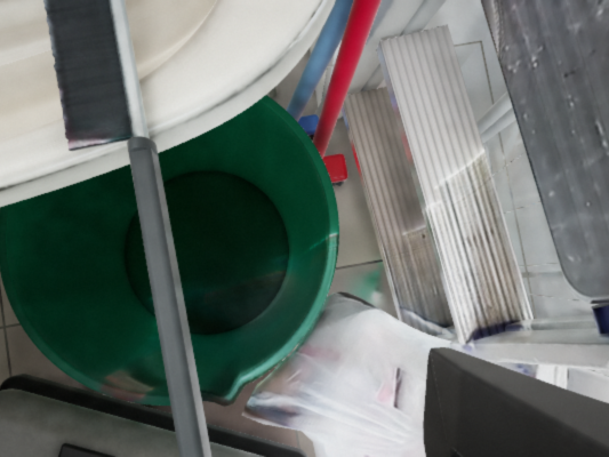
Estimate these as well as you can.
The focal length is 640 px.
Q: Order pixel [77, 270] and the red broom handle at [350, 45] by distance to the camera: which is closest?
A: red broom handle at [350, 45]
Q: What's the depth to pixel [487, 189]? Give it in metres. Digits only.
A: 0.675
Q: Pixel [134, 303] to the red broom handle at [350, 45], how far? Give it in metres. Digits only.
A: 0.622
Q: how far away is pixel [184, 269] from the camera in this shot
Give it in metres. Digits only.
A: 1.082
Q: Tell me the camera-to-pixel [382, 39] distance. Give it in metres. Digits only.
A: 0.713
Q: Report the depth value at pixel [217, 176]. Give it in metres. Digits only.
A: 1.100
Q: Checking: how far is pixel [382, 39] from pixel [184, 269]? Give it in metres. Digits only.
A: 0.544
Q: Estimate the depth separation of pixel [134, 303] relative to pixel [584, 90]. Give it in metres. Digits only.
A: 0.640
